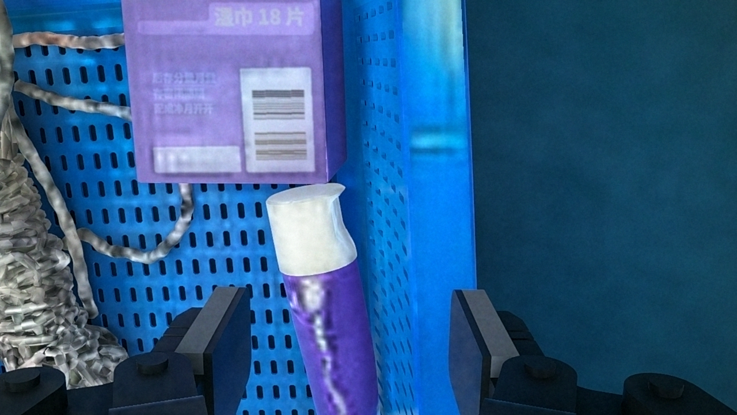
Which is the closer one to the gripper tips, the purple tube @ 345,385 or the point at 64,67?
the purple tube @ 345,385
how much do we translate the arm in the plane normal to the approach direction to target the point at 700,51
right: 5 in, then up: 2 in
Give the along-axis distance from the fingertip plane to the point at 240,257.
about 6 in
What is the depth gap between the gripper fingertips and the point at 700,51, along the approach direction only?
about 5 in
Which way, and how far, should the hand shift sideways to be centered on the point at 240,257?
left: 2 in
